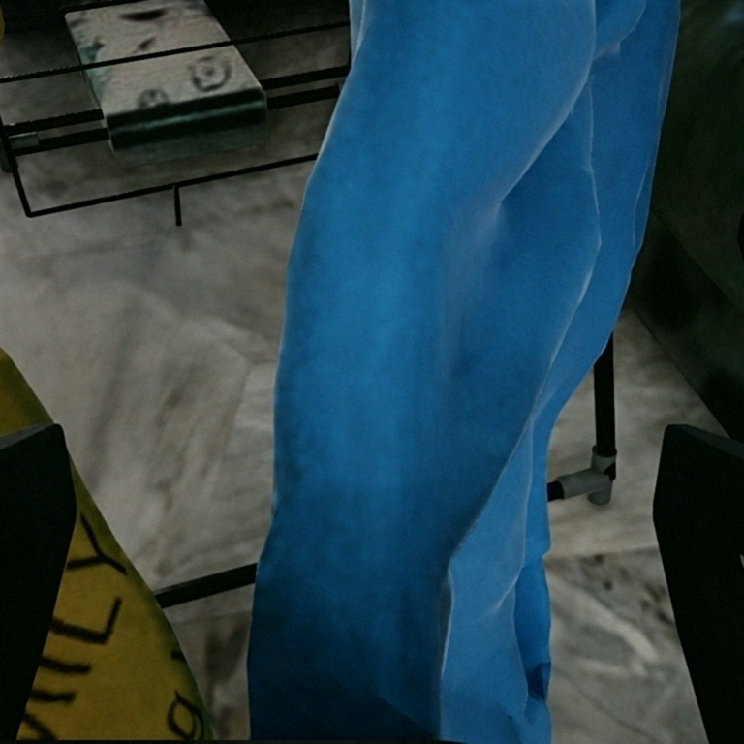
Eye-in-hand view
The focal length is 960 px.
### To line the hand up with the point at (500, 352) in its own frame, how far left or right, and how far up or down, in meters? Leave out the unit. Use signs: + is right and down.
(0.018, -0.013)

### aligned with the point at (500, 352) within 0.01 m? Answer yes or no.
no

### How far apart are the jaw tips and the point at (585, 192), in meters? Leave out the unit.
0.077

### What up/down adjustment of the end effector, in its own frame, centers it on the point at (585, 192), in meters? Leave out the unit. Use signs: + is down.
-0.017

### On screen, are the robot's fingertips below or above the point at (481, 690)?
above

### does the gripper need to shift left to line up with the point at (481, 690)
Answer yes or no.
no

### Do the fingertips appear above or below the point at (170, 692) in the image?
above

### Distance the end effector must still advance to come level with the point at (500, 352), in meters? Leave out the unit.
0.007

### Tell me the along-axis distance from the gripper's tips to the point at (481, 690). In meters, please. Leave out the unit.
0.194

